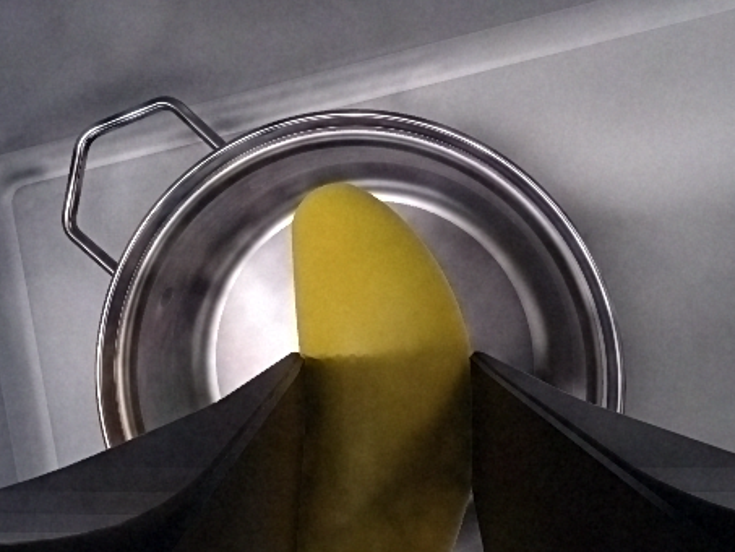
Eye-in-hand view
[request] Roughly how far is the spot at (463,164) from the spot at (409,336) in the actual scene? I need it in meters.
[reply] My estimate is 0.042 m.
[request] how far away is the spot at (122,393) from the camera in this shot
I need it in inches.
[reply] Somewhere near 5.4 in.
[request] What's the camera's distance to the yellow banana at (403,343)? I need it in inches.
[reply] It's 3.9 in away.
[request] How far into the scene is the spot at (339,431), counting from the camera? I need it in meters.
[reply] The depth is 0.098 m.
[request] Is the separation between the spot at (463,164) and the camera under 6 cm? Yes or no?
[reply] no
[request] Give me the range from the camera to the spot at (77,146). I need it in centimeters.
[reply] The depth is 14.1 cm.
